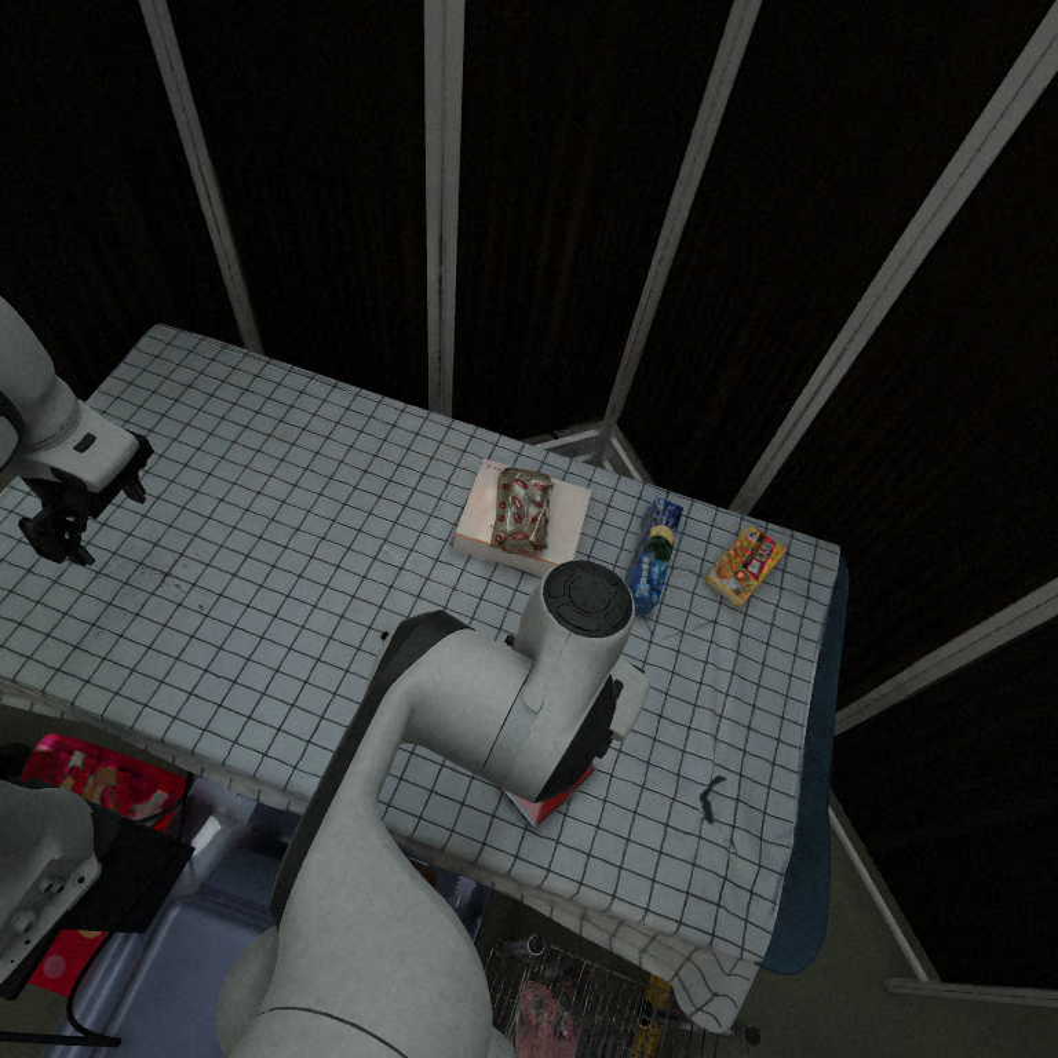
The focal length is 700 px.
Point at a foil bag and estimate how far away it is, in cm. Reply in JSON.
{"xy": [513, 533], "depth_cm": 114.8}
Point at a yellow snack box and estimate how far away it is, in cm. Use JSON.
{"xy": [743, 558], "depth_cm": 123.9}
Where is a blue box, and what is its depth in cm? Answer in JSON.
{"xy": [652, 568], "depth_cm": 116.8}
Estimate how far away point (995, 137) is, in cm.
85.1
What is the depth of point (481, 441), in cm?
132.9
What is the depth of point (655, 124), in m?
1.265
